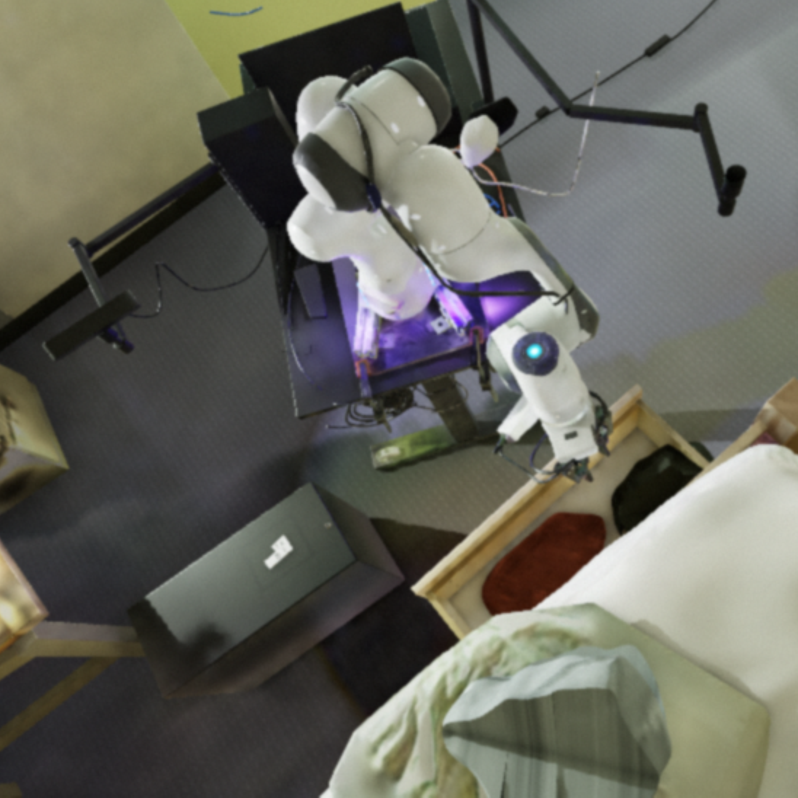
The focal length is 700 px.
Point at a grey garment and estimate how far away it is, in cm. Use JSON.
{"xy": [596, 746], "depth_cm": 71.0}
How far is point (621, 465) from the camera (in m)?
1.56
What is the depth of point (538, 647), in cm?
87.1
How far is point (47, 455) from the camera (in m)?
2.31
